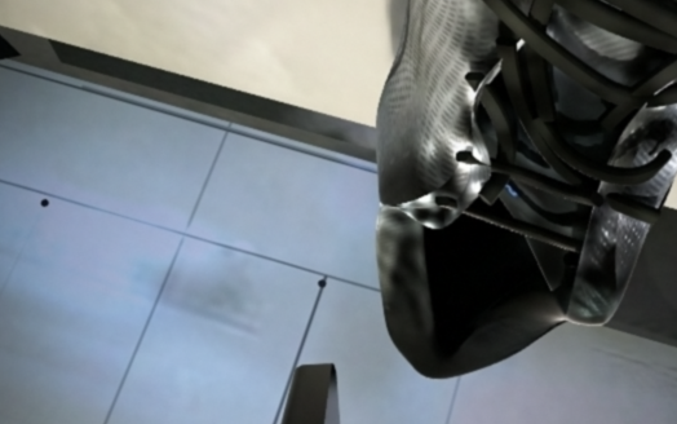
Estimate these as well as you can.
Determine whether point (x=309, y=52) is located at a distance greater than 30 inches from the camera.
no

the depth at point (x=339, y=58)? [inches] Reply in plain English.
Point (x=339, y=58) sits 15 inches from the camera.

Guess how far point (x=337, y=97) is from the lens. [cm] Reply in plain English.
The camera is separated from point (x=337, y=97) by 40 centimeters.

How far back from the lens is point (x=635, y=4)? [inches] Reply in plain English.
Point (x=635, y=4) is at a depth of 7 inches.

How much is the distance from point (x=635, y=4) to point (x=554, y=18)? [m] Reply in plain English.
Straight-line distance, point (x=635, y=4) to point (x=554, y=18): 0.02 meters.

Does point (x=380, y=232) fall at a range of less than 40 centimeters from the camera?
yes

